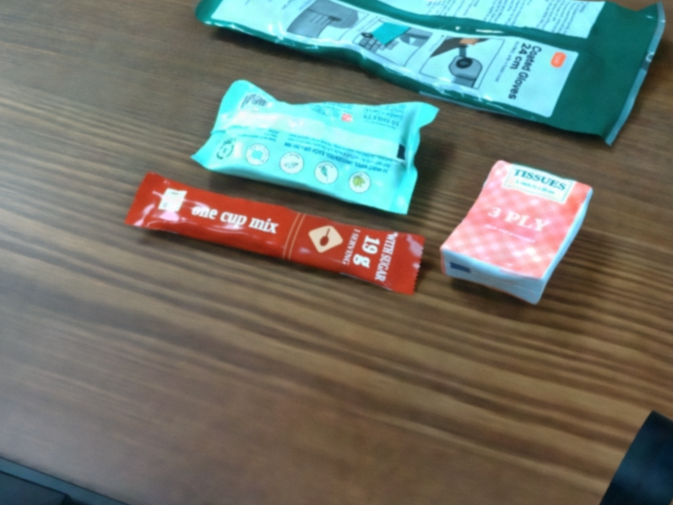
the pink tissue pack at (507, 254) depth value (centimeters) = 42
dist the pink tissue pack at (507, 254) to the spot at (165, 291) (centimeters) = 17
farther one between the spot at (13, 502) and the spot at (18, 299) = spot at (18, 299)
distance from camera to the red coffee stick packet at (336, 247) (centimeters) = 45
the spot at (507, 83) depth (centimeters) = 54
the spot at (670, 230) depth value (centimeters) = 47
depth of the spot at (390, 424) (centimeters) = 39
